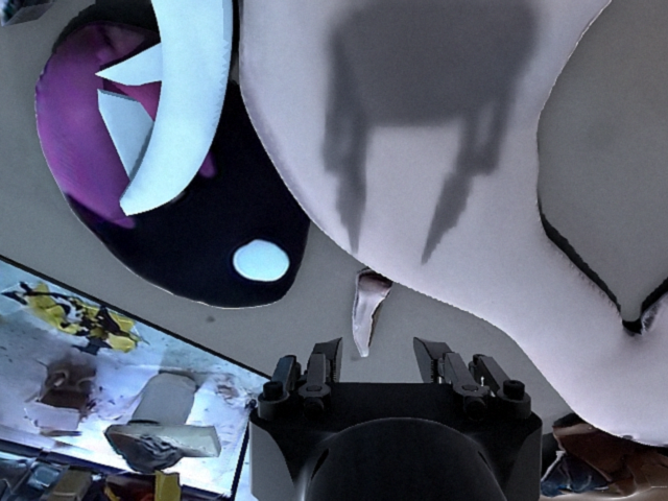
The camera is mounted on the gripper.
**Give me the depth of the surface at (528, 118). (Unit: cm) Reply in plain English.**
That's 18.9 centimeters.

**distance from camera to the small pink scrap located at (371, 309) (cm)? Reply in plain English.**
It's about 29.7 centimeters away.

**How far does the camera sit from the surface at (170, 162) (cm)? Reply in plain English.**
18.1 centimeters, roughly.

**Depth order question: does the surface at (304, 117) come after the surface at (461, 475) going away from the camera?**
yes

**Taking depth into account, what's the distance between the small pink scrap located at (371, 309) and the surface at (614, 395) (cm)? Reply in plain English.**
25.9 centimeters

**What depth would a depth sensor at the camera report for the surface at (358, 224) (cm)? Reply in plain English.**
The surface at (358, 224) sits about 22.9 centimeters away.

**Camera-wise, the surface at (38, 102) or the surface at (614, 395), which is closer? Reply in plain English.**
The surface at (38, 102), by the look of it.

